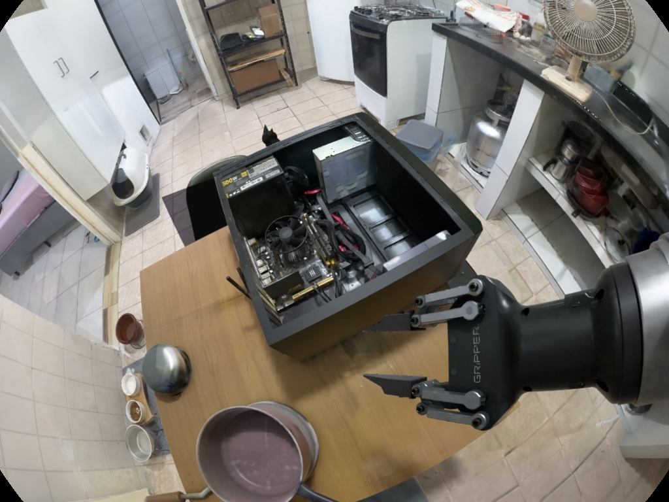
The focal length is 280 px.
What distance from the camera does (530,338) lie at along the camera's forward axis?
0.104 m

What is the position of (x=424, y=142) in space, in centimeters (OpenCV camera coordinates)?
(51.4, -62.2, 143.6)

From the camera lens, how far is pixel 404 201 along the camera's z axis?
61.1 cm

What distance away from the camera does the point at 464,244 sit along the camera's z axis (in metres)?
0.426

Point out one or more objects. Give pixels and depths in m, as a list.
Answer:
- saucepan [263,453]: 0.395 m
- pot lid [613,242]: 0.804 m
- round metal container [163,377]: 0.467 m
- table fan [572,82]: 0.683 m

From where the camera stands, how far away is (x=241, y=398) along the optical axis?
0.495 meters

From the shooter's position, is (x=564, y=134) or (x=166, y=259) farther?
(x=564, y=134)

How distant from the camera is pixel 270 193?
584mm

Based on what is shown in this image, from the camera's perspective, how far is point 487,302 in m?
0.138

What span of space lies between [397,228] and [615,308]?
593 mm

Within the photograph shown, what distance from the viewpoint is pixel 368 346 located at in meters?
0.527

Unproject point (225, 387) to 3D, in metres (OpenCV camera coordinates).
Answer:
(-0.234, 0.293, 0.508)

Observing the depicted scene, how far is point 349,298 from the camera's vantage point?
38.8 centimetres

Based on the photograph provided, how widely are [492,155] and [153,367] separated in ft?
6.130

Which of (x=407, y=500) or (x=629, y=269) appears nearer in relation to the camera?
(x=629, y=269)

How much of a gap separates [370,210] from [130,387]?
62.51 inches

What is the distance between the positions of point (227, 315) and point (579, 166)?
1479 mm

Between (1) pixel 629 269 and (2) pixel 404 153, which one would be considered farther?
(2) pixel 404 153
